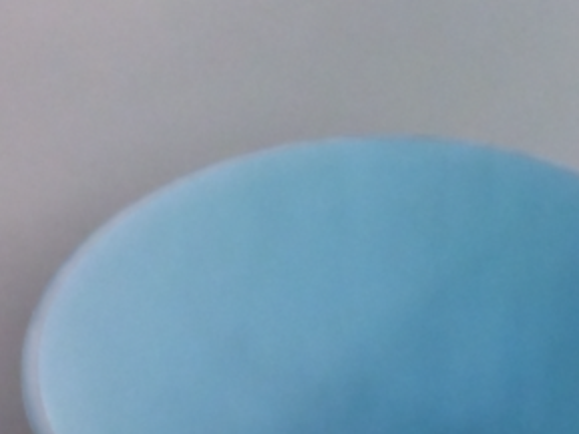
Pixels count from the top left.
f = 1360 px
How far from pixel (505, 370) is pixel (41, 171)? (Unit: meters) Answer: 0.07 meters
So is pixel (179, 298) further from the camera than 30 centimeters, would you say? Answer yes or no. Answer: no
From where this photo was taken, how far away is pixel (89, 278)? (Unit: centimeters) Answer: 16 centimeters
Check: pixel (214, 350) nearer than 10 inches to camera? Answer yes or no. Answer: yes
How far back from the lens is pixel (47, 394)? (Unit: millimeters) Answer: 143 millimeters
